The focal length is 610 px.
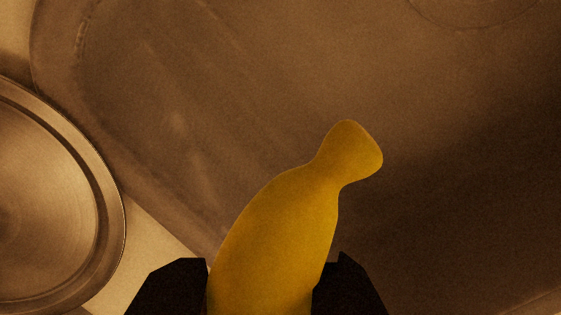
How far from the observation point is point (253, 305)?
109 millimetres

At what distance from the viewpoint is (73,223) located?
0.607 ft

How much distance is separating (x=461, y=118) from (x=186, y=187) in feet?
0.402

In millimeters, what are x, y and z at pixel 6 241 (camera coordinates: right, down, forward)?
(-85, 26, 188)

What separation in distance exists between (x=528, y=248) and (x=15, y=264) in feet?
0.569

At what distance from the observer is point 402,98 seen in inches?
9.59

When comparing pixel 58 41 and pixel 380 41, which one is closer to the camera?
pixel 58 41

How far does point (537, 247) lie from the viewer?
0.213 m

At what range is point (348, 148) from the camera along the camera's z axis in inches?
3.96

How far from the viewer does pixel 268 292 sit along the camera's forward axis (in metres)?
0.108

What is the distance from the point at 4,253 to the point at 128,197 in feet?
0.145

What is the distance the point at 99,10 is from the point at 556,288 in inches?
6.49

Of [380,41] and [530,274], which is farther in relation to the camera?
[380,41]

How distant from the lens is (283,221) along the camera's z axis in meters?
0.104

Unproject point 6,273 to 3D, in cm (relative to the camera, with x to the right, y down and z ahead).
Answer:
(-8.8, 3.7, 19.6)

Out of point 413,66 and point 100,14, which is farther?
point 413,66

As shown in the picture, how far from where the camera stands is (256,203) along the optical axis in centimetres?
10.8
